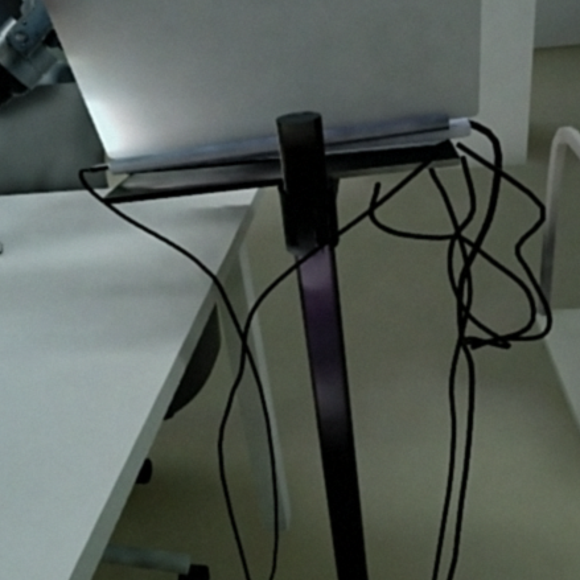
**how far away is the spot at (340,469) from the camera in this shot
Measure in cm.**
65 cm

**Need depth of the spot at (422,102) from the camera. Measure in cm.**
54 cm

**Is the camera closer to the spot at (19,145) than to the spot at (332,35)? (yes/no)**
No

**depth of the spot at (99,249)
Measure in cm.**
82 cm

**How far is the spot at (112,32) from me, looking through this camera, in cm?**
52 cm

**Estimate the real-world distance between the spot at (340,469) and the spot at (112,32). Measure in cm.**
48 cm

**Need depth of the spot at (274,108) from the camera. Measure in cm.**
56 cm

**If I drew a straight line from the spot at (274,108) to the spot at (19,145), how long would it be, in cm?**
70 cm

